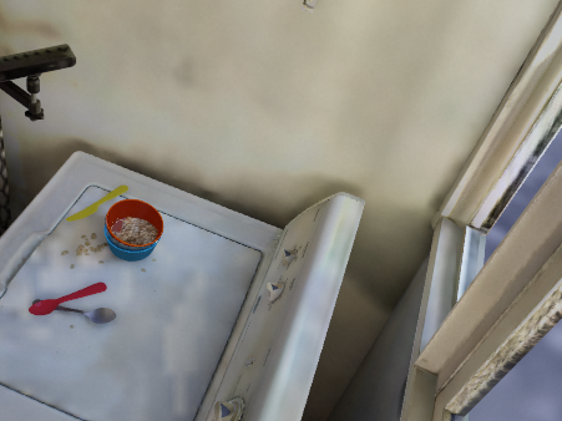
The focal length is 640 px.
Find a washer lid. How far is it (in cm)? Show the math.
Location: (147, 358)
Opposite edges: (18, 270), (220, 356)
Size in the image = √((220 - 18)² + (356 - 270)²) = 220 px
True size ≈ 44.2 cm
Distance = focal length · true size / size in the image = 640 · 44.2 / 220 = 128.6 cm
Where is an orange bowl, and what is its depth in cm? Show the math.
Location: (157, 222)
Opposite edges: (107, 222), (162, 222)
Size in the image = 162 - 107 = 55 px
True size ≈ 11.7 cm
Distance = focal length · true size / size in the image = 640 · 11.7 / 55 = 136.1 cm
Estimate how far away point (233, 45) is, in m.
1.295
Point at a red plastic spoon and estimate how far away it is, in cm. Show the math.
Location: (91, 289)
Opposite edges: (31, 312), (104, 283)
Size in the image = √((104 - 31)² + (312 - 283)²) = 79 px
True size ≈ 15.3 cm
Distance = focal length · true size / size in the image = 640 · 15.3 / 79 = 123.9 cm
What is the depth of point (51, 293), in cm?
127.0
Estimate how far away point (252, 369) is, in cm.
111.0
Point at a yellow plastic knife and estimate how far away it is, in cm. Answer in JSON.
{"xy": [105, 198], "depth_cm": 146.2}
